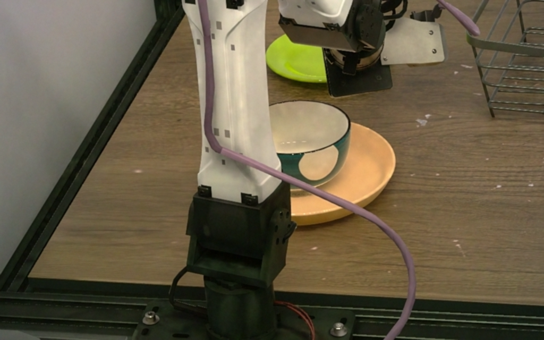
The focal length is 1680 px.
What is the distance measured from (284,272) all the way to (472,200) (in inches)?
8.65

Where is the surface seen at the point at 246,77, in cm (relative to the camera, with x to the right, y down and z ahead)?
(-2.1, -7.8, 141.6)

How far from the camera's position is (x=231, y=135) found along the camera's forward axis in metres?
1.439

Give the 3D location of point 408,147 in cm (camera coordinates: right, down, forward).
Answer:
(14.8, -2.4, 181.9)

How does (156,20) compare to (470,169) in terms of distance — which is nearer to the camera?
(470,169)

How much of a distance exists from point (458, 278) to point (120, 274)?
13.08 inches

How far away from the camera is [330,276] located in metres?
1.620

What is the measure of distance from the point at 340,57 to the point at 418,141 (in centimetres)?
19.1

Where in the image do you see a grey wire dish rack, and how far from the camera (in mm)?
(532, 52), 1755 mm

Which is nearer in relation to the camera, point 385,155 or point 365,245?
point 365,245

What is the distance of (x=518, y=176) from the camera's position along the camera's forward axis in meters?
1.746

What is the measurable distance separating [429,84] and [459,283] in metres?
0.406

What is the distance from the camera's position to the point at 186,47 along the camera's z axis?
208.0 centimetres

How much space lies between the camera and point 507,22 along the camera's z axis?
81.11 inches

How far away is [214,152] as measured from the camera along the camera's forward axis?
1.455 meters

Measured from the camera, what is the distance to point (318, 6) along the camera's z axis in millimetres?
1534

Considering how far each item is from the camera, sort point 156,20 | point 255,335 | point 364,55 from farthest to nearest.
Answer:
1. point 156,20
2. point 364,55
3. point 255,335

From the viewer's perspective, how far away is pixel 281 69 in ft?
6.456
